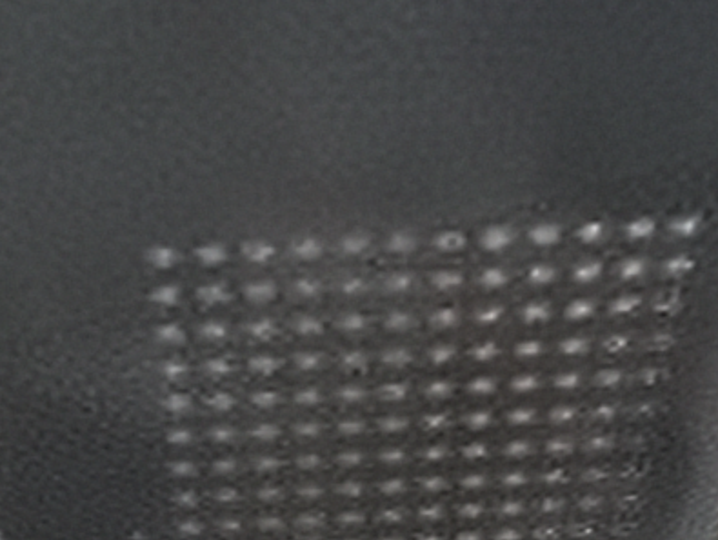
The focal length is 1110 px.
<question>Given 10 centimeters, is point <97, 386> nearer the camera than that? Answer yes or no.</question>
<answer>no</answer>
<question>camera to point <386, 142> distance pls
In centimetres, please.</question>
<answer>13.2 centimeters</answer>
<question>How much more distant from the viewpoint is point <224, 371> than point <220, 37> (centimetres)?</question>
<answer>3.0 centimeters</answer>
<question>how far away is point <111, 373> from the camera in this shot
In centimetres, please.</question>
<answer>15.1 centimeters</answer>
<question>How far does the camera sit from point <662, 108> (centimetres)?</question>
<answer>13.3 centimeters</answer>
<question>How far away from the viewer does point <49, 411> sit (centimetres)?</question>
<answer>15.4 centimeters</answer>
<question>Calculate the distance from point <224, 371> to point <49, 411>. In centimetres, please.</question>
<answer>2.5 centimeters</answer>
